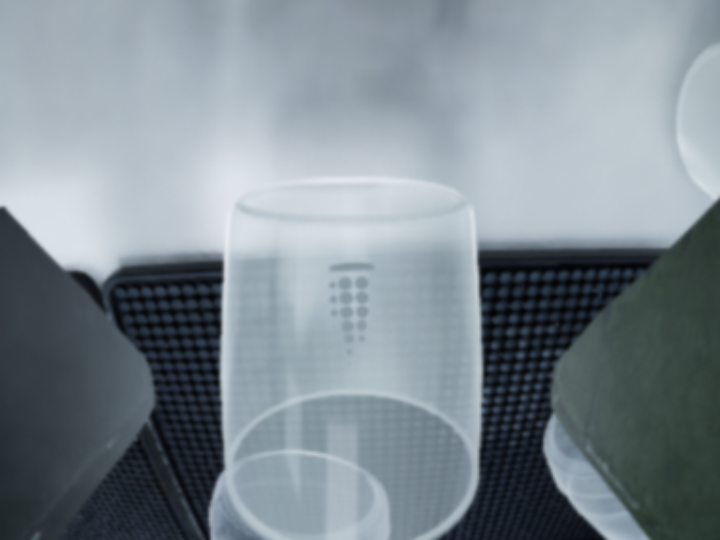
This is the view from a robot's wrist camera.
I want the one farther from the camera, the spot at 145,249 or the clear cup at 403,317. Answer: The spot at 145,249
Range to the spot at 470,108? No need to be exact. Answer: Roughly 16 cm
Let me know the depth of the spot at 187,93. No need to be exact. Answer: Roughly 15 cm
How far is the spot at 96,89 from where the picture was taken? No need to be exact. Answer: Roughly 15 cm
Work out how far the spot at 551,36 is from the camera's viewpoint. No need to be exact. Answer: Roughly 15 cm
